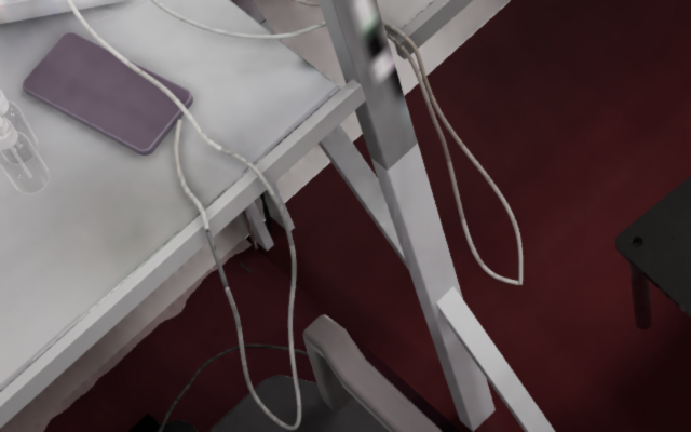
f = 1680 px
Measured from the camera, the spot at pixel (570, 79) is 7 feet away.
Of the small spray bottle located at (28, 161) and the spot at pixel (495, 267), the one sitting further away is the spot at pixel (495, 267).
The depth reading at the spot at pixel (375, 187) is 6 feet.
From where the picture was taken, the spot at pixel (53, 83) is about 5 feet away.
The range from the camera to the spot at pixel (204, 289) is 7 feet.
